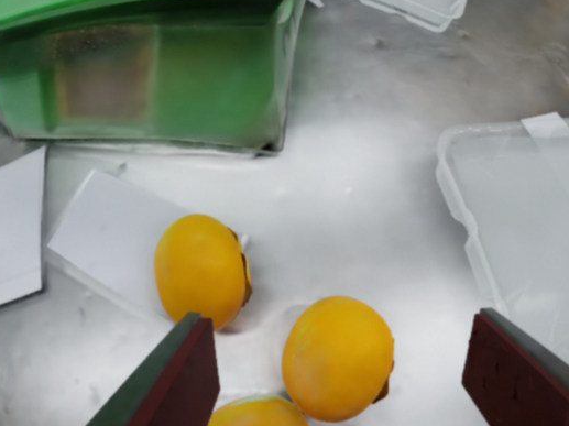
Input: Where along the depth axis is the loose persimmon seen at x=194, y=259, counting from the camera?
Output: The loose persimmon seen at x=194, y=259 sits about 138 millimetres away.
Input: Distance between the white paper seen at x=3, y=200 and the loose persimmon seen at x=194, y=259 please
Output: Roughly 191 millimetres.
Input: Could you estimate how far the white paper seen at x=3, y=200 is from the camera?
Output: It's 206 millimetres away.
Input: What is the depth value of the point at x=324, y=221?
Output: 201 millimetres from the camera.
Input: Please tell me the depth of the point at x=185, y=151 as seen from the camera.
Output: The depth is 223 millimetres.
Input: From the viewpoint of this shot, is the point at x=455, y=32 under 200 millimetres away? (yes/no)
Output: No.
Input: Work out how far the point at x=153, y=122 is from the point at x=104, y=59.
Output: Somewhere around 52 millimetres.
